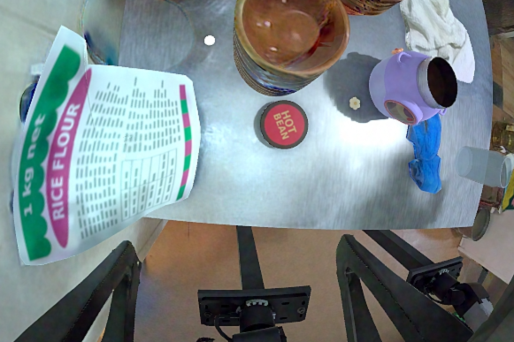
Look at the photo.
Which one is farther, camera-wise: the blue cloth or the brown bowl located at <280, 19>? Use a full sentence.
Of the blue cloth and the brown bowl located at <280, 19>, the more distant from the viewpoint is the blue cloth.

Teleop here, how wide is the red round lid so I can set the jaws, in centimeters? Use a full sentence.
To fit around the red round lid, the fingers should spread 7.1 cm.

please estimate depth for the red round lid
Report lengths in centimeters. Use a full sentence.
The red round lid is at a depth of 33.4 cm.

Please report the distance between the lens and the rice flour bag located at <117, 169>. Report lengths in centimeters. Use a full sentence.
The rice flour bag located at <117, 169> is at a depth of 20.8 cm.

